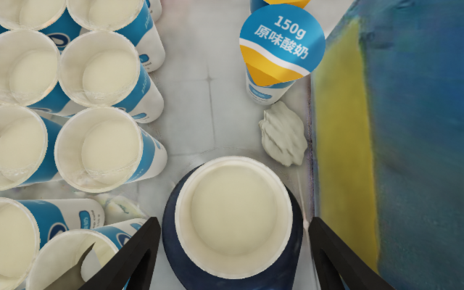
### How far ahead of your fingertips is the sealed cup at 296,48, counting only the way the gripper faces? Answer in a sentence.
The sealed cup at 296,48 lies ahead of the gripper tips, along the gripper axis, by 121 millimetres.

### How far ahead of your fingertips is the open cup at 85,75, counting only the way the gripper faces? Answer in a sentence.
The open cup at 85,75 lies ahead of the gripper tips, along the gripper axis, by 127 millimetres.

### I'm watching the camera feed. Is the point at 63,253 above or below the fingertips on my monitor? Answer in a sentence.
The point at 63,253 appears below the fingertips in the picture.

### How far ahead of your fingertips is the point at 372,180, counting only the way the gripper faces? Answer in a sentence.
The point at 372,180 lies ahead of the gripper tips, along the gripper axis, by 31 millimetres.

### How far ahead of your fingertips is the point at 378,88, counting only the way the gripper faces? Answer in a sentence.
The point at 378,88 lies ahead of the gripper tips, along the gripper axis, by 65 millimetres.

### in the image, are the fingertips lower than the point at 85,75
Yes.

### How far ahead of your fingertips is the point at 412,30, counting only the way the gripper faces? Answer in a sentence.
The point at 412,30 lies ahead of the gripper tips, along the gripper axis, by 61 millimetres.

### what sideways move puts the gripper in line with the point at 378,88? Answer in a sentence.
Seen from the wrist camera, the point at 378,88 is offset from the fingertips by 98 millimetres to the right.

